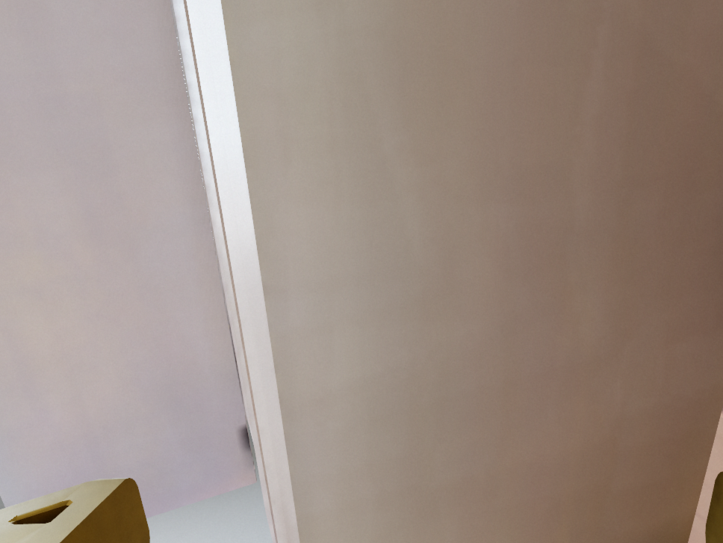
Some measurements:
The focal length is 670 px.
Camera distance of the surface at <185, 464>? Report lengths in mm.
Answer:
170
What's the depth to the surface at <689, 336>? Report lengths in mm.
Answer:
67
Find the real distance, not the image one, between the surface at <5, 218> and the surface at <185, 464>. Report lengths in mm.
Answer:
74
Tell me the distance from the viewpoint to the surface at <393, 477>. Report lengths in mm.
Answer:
63
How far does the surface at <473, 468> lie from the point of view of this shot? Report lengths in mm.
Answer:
66
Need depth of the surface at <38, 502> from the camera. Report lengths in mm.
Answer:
86
